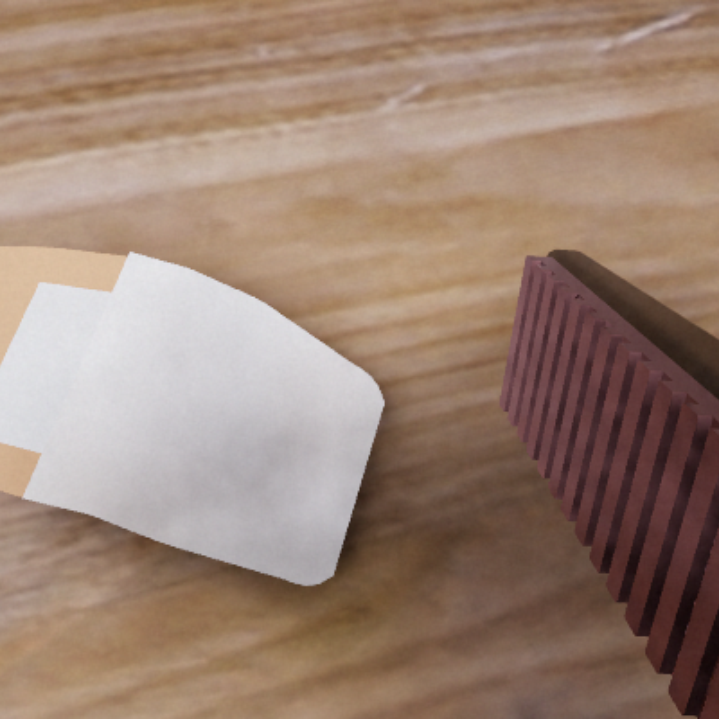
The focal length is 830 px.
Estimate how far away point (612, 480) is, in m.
0.071
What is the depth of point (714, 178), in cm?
19.0
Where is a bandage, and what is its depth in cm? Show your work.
Position in the image: (112, 416)
Opposite edges: (118, 524), (195, 271)
Span in the image = √((195 - 118)² + (524 - 271)²) = 264 px
Real span ≈ 5.1 cm
Distance = focal length · real span / span in the image = 830 · 5.1 / 264 = 16.0 cm
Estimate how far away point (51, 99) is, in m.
0.182
